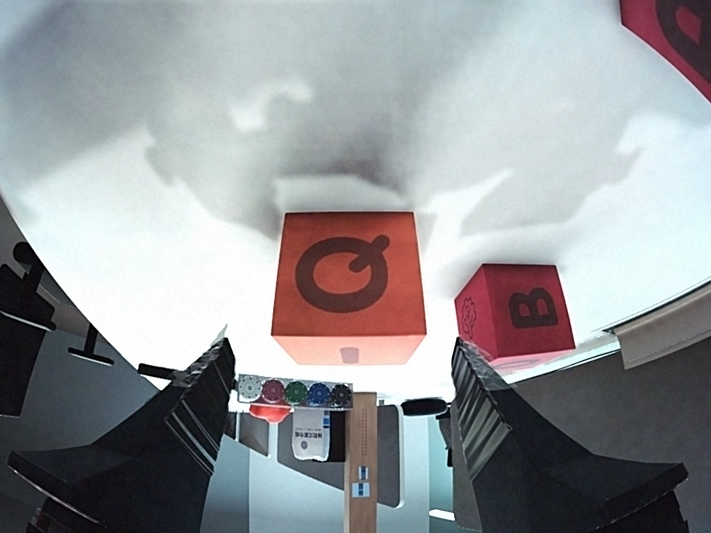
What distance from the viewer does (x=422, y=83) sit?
0.235 ft

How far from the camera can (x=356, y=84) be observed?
0.073 m

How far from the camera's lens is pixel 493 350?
138 mm

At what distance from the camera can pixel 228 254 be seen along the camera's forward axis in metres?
0.148

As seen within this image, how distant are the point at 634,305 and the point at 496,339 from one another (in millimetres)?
238

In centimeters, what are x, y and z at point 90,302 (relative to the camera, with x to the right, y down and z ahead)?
(-24.5, 3.3, 22.0)

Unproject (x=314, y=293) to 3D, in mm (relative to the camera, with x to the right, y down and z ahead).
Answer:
(-13, 9, 104)

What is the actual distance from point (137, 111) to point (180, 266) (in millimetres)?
103

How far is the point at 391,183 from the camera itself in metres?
0.106

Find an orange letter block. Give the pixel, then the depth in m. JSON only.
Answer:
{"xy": [322, 303], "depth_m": 0.102}

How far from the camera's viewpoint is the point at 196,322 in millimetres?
248

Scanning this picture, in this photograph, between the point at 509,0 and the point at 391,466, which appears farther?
the point at 391,466

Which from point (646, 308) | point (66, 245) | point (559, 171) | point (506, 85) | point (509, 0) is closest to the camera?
point (509, 0)

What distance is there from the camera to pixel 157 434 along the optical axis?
0.197ft

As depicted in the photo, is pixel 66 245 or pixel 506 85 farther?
pixel 66 245

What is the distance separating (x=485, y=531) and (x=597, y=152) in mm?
131

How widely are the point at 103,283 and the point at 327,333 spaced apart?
0.197 meters

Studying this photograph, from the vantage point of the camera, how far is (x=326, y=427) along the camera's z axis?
1.872 ft
